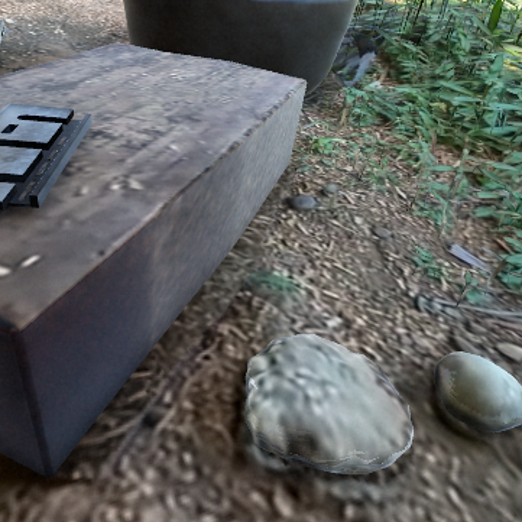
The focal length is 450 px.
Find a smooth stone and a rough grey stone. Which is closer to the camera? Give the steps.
Smooth stone: pixel (485, 396), depth ≈ 17.0 cm
Rough grey stone: pixel (363, 420), depth ≈ 15.0 cm
Depths: 15.0 < 17.0
Closer to the camera: rough grey stone
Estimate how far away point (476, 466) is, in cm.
16.3
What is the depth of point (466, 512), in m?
0.151
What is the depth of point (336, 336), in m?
0.207
